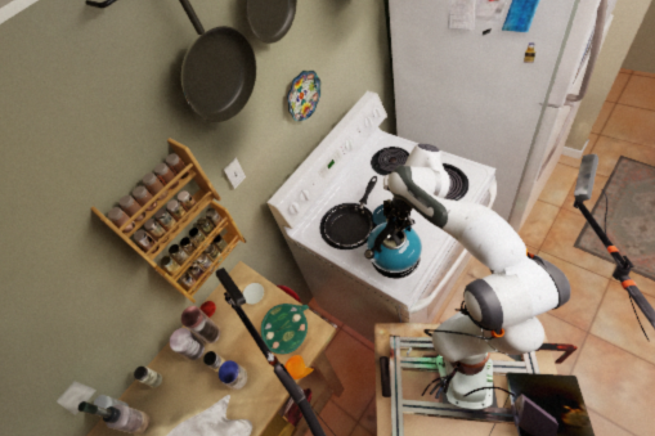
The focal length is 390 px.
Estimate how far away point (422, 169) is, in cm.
112.6
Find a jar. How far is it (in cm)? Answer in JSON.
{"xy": [184, 338], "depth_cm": 145.4}
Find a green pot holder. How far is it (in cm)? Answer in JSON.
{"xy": [290, 320], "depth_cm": 151.8}
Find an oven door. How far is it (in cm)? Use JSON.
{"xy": [454, 254], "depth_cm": 173.8}
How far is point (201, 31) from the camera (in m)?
1.05
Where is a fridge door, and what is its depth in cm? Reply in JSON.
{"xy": [541, 169], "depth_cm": 185.8}
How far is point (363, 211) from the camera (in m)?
1.70
